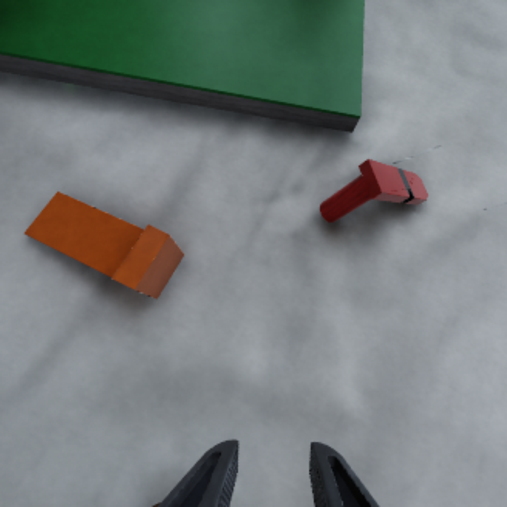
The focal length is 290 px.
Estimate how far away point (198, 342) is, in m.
0.138
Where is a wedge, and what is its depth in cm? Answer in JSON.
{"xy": [141, 257], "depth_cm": 11.5}
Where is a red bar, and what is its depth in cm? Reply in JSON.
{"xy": [371, 176], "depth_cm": 13.3}
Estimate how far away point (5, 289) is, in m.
0.134
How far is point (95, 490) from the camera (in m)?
0.122
